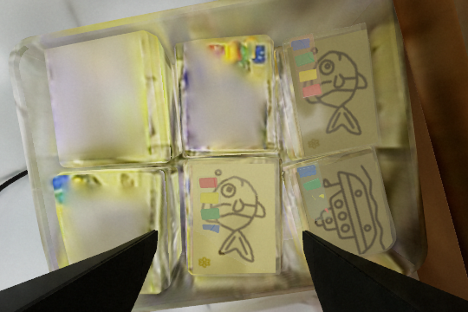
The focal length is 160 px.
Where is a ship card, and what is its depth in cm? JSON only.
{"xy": [344, 217], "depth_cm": 17.2}
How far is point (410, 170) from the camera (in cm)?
14.8
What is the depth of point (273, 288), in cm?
15.6
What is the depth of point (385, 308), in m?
0.045
